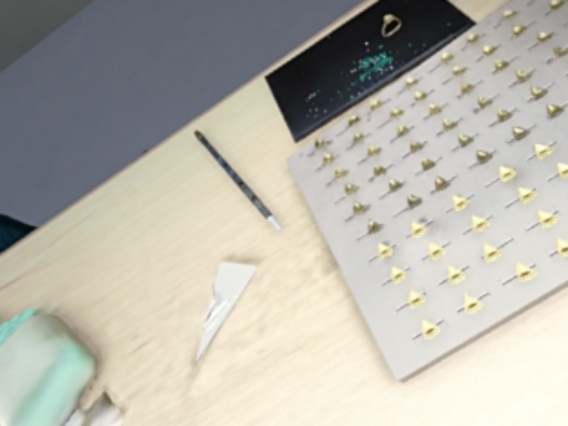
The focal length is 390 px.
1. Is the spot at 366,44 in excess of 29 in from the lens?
No
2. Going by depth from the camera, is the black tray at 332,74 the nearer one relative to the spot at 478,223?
No
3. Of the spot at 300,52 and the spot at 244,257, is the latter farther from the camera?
No
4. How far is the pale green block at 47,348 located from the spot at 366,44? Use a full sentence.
The segment joining the pale green block at 47,348 and the spot at 366,44 has a length of 14.4 in.
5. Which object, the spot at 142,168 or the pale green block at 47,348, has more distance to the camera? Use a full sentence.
Comparing the spot at 142,168 with the pale green block at 47,348, the object at greater depth is the spot at 142,168.
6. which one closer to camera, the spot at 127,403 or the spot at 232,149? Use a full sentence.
When the spot at 127,403 and the spot at 232,149 are compared by distance to the camera, the closer is the spot at 127,403.
